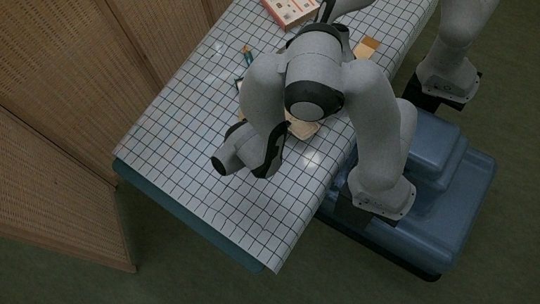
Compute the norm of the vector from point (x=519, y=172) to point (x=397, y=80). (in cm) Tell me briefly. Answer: Best guess: 80cm.
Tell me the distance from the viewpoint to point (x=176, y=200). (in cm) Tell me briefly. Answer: Depth: 138cm.
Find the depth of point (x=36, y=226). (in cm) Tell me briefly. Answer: Approximately 130cm.
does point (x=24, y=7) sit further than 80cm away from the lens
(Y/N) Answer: Y
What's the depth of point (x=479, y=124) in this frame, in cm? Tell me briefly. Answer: Maybe 217cm.
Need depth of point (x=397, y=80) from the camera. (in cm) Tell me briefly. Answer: I'd estimate 232cm.
